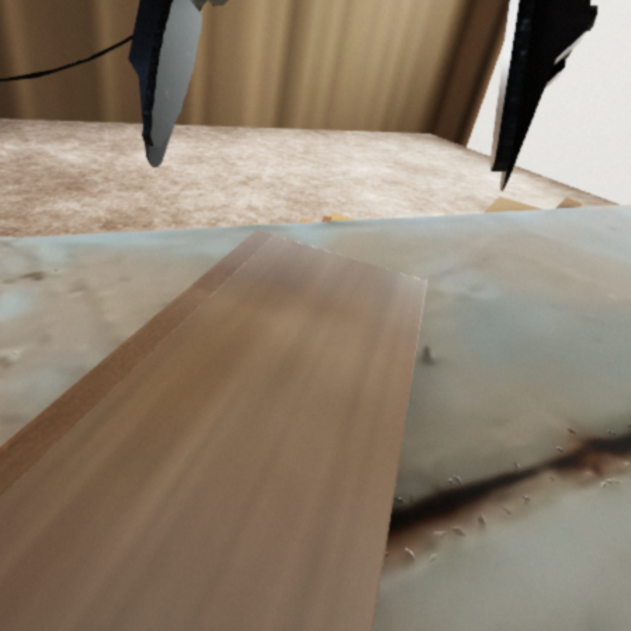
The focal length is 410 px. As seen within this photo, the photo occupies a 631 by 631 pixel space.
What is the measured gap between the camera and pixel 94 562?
0.074 meters

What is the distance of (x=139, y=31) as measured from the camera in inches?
4.53

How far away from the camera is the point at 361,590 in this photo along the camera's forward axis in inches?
3.29

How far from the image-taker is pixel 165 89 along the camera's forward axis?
4.67 inches

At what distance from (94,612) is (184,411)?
4.1cm

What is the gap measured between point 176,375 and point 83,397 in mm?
23

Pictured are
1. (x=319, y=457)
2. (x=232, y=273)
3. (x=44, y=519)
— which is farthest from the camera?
(x=232, y=273)

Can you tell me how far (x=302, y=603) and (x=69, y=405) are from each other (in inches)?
2.56

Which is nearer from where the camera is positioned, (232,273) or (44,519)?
(44,519)

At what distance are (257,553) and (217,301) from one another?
0.078 m

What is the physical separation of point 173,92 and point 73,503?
122mm

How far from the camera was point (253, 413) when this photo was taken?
10.7 centimetres

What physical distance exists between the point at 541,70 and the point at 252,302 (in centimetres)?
10.3

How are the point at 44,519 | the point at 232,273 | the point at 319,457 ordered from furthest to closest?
the point at 232,273 > the point at 319,457 > the point at 44,519

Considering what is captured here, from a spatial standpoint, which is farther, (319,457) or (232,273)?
(232,273)

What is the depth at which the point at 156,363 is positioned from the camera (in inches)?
4.40

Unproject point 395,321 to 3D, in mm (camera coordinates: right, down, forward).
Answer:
(25, -1, 152)

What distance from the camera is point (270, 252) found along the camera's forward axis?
0.571ft

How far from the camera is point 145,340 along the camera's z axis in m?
0.117

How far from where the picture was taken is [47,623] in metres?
0.067

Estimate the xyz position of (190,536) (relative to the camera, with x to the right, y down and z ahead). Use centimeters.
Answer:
(-2.6, 4.0, 8.2)

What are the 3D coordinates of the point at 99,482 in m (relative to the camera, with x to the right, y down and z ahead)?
(-0.046, 0.033, 0.084)
